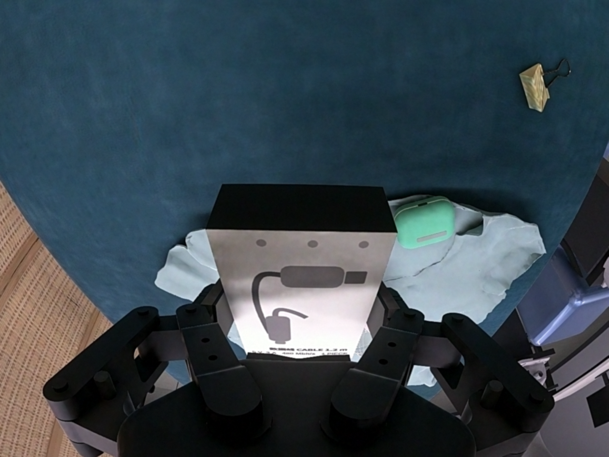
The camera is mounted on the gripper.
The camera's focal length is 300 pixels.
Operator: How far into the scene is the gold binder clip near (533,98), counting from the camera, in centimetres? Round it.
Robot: About 17 cm.
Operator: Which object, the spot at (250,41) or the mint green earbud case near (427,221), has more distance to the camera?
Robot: The mint green earbud case near (427,221).
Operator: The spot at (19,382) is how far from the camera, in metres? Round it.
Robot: About 0.51 m.
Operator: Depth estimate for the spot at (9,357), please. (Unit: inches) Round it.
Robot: About 19 in.
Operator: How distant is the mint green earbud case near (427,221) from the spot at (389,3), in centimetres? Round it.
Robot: About 16 cm.
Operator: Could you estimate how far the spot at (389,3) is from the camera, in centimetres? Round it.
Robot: About 14 cm.
